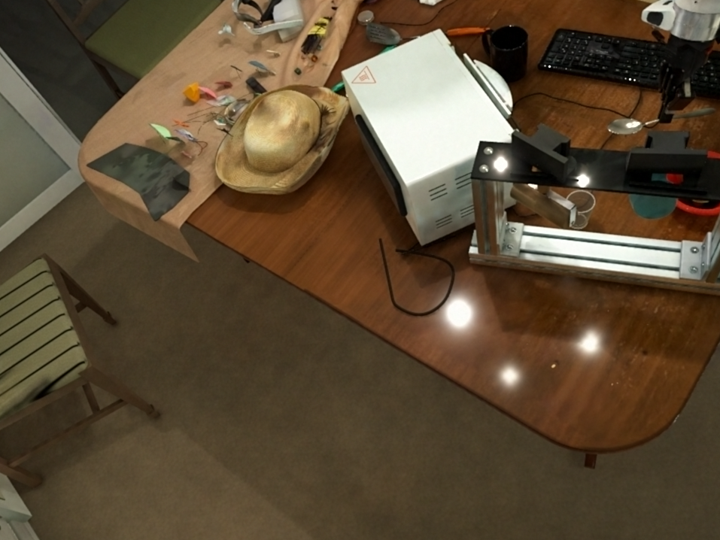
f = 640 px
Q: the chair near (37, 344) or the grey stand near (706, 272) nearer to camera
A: the grey stand
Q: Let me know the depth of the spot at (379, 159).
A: 1.23 metres
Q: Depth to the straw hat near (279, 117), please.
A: 1.39 metres
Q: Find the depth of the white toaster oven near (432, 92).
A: 1.23 metres
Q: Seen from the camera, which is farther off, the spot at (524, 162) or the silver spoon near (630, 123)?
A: the silver spoon near (630, 123)
